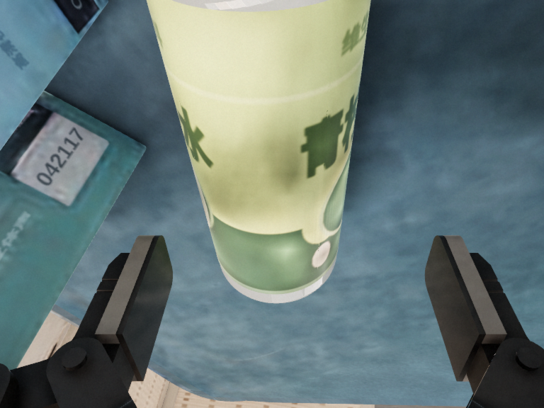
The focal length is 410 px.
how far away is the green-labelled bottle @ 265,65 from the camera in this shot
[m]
about 0.098 m

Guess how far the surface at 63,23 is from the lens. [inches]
about 5.3 in

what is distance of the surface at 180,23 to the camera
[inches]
about 3.8 in

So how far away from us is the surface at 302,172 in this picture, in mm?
about 128 mm

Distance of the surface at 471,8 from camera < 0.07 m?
no

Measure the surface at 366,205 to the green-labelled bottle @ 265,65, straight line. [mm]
about 138 mm

